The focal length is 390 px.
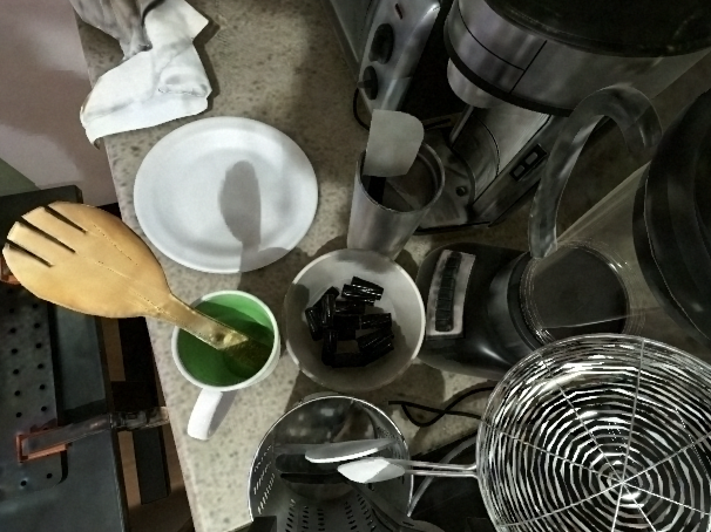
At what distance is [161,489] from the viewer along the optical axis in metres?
1.06

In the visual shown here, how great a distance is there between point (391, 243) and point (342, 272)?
0.09 metres

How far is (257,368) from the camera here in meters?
0.44

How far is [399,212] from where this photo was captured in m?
0.33

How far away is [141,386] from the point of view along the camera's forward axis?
3.557ft

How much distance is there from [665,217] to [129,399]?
3.766ft

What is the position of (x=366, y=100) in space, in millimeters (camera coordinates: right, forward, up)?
(18, 544, 230)

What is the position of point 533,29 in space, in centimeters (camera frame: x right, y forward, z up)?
(11.7, 25.0, 15.4)

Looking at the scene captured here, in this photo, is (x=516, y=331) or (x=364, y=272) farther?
(x=364, y=272)

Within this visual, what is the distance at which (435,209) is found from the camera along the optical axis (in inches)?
20.83

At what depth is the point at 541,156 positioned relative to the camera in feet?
1.27

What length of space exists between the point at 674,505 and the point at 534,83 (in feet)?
1.49

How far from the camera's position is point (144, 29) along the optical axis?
530 mm

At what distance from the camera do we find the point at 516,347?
0.38 m

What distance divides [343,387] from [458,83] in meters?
0.31

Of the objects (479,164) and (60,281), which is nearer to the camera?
(60,281)

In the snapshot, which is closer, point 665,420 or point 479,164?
point 665,420
